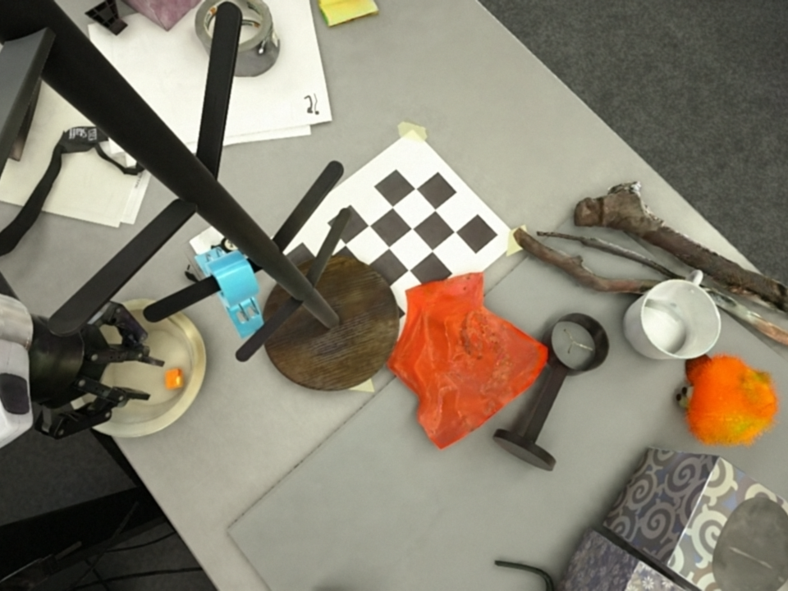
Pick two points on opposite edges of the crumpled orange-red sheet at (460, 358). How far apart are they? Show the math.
Physical size ≈ 18.7 cm
Opposite edges: (405, 289), (500, 408)
Size in the image = √((500 - 405)² + (408 - 289)²) = 152 px
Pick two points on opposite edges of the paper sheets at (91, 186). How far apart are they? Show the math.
Physical size ≈ 12.0 cm
Opposite edges: (58, 175), (140, 204)
Size in the image = √((140 - 58)² + (204 - 175)²) = 87 px
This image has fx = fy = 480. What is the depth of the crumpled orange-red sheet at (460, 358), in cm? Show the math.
Distance from the camera = focal length × physical size / size in the image = 480 × 18.7 / 152 = 59.1 cm
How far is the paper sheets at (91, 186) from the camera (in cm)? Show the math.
Distance from the camera = focal length × physical size / size in the image = 480 × 12.0 / 87 = 66.2 cm
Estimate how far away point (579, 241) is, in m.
0.628
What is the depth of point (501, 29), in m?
0.709
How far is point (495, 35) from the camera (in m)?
0.707
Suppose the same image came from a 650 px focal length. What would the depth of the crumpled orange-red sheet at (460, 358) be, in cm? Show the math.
Distance from the camera = focal length × physical size / size in the image = 650 × 18.7 / 152 = 80.0 cm
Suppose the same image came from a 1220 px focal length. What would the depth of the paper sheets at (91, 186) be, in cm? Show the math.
Distance from the camera = focal length × physical size / size in the image = 1220 × 12.0 / 87 = 168.3 cm
